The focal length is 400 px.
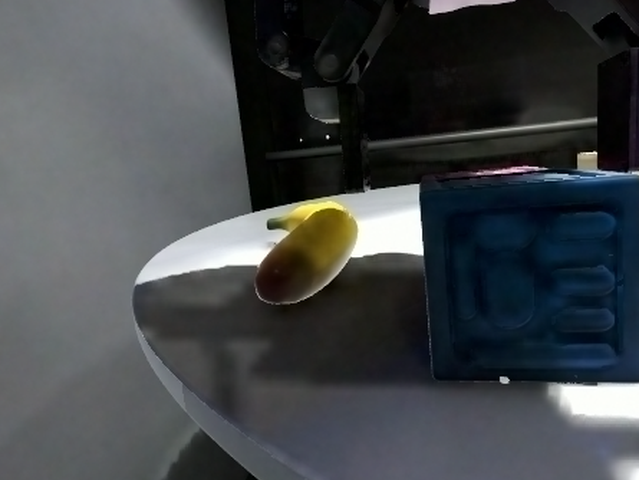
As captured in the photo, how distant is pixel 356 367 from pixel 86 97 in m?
0.717

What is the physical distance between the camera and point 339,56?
0.408 feet

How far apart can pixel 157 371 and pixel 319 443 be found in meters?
0.090

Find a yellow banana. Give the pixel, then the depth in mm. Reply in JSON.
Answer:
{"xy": [308, 266], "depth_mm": 178}

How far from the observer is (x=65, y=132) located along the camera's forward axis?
2.047 feet

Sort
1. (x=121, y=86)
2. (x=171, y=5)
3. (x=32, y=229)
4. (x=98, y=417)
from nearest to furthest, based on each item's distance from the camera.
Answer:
(x=32, y=229) → (x=98, y=417) → (x=121, y=86) → (x=171, y=5)

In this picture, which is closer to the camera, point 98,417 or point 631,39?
point 631,39

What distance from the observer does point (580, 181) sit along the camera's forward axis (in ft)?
0.304

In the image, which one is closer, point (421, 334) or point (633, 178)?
point (633, 178)

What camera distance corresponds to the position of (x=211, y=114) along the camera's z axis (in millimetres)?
1028

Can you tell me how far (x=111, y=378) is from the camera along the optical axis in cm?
69.5

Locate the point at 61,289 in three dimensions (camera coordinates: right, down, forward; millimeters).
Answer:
(-372, 69, 612)

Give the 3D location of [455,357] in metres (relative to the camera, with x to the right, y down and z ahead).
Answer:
(0.038, 0.032, 0.110)

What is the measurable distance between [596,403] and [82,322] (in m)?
0.701

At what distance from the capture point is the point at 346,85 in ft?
0.420

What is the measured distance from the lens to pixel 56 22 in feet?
2.014

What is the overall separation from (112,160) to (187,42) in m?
0.403

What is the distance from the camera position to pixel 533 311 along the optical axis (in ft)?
0.336

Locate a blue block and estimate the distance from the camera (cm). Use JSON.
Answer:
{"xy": [523, 262], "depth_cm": 10.0}
